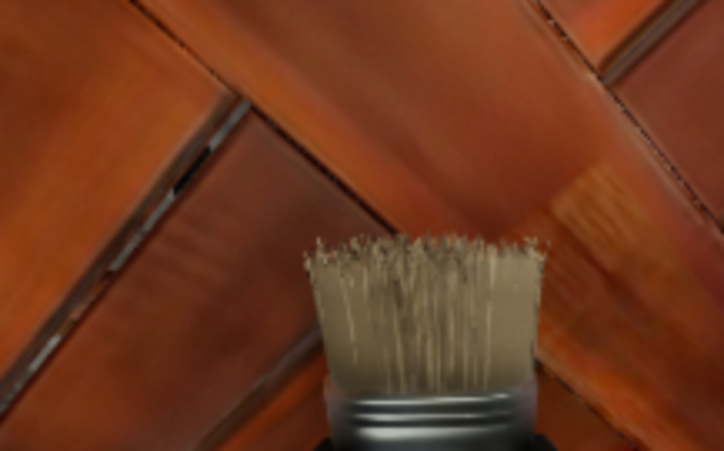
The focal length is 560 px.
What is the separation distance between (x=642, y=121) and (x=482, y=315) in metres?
0.054

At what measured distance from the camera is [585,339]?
121 mm

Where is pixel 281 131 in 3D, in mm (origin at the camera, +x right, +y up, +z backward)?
(-13, 17, -112)

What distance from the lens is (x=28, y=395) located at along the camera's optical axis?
0.143m

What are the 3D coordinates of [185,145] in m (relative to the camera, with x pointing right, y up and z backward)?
(-0.032, 0.015, -0.115)

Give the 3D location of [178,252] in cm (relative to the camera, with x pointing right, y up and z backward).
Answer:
(-3.6, -0.6, -12.4)

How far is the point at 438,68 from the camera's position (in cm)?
10.3

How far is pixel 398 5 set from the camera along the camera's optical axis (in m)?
0.100

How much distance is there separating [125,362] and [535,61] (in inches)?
4.39

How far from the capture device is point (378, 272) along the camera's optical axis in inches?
3.12

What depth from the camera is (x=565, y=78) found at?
0.101 metres

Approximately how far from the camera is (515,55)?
0.329 feet

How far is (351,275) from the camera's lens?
0.082 m

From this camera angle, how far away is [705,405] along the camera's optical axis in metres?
0.125
